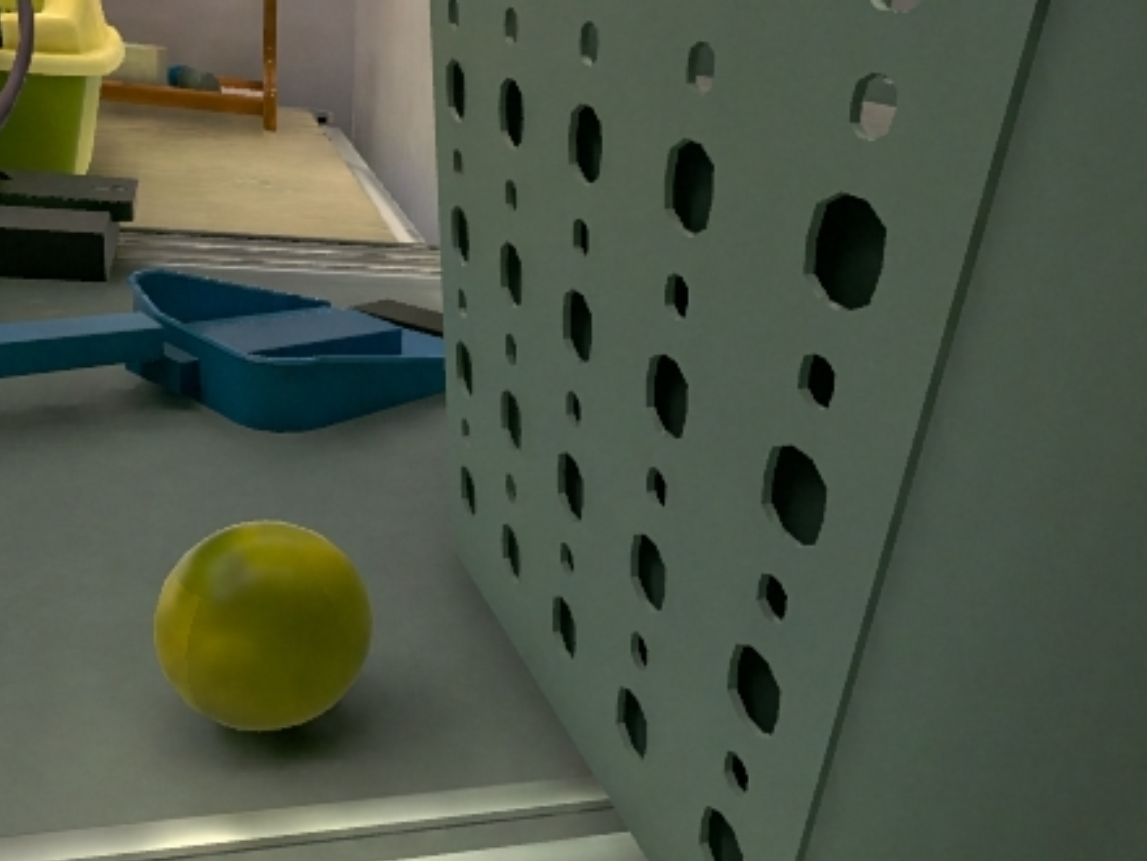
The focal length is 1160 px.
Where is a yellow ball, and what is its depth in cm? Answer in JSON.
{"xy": [295, 601], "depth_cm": 22.6}
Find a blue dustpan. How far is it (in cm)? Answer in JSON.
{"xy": [37, 348], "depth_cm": 37.4}
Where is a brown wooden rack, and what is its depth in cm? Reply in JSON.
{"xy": [222, 100], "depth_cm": 108.6}
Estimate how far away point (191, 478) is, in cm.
35.9
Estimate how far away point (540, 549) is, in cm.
25.7
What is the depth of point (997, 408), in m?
0.121
